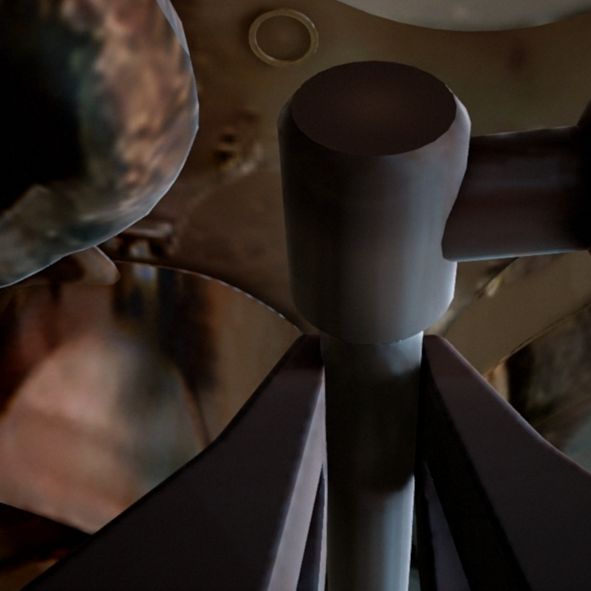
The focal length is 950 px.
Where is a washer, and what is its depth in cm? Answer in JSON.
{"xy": [280, 63], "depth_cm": 35.8}
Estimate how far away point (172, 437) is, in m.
0.402
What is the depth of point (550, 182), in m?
0.077
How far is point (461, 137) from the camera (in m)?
0.075
